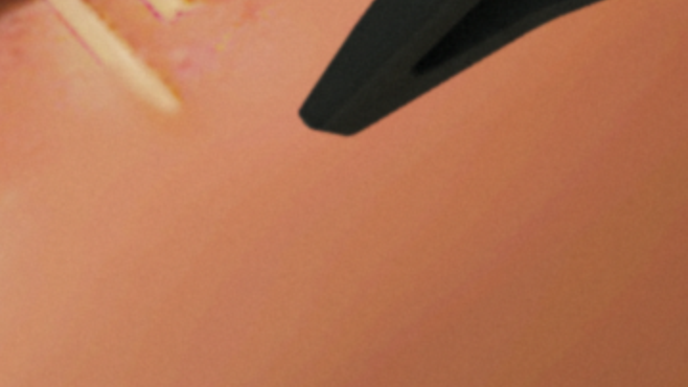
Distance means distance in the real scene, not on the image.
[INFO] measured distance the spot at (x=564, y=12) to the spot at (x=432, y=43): 1 inch
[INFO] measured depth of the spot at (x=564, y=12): 10 inches
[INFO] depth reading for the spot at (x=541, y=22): 10 inches
